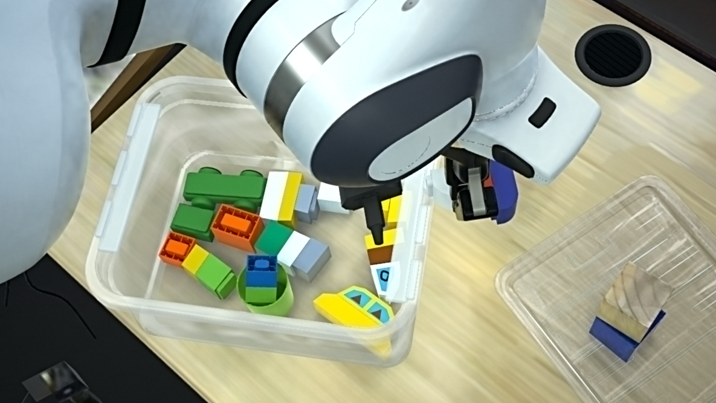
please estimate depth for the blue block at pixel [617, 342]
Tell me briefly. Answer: Along the camera's viewing axis, the blue block at pixel [617, 342] is 91.3 cm out.
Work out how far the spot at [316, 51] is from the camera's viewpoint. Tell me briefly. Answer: From where the picture was taken, the spot at [316, 51] is about 47.5 cm away.
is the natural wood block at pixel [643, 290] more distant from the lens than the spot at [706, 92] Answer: No.
